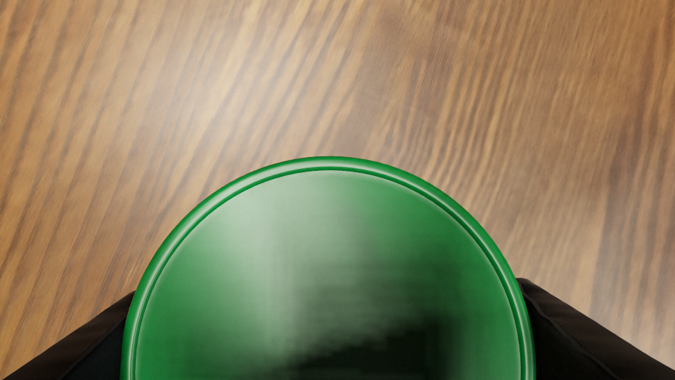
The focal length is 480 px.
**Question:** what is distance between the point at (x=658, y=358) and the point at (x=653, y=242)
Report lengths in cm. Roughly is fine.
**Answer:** roughly 5 cm

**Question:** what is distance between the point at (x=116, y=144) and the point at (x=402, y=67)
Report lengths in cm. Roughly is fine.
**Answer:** roughly 12 cm

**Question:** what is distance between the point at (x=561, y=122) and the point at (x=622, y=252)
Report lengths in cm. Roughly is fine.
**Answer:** roughly 6 cm

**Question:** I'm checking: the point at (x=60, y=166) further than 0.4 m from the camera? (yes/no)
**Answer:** no

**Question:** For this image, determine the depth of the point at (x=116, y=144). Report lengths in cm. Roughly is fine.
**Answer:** roughly 19 cm

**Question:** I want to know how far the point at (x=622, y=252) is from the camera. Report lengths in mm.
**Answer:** roughly 194 mm

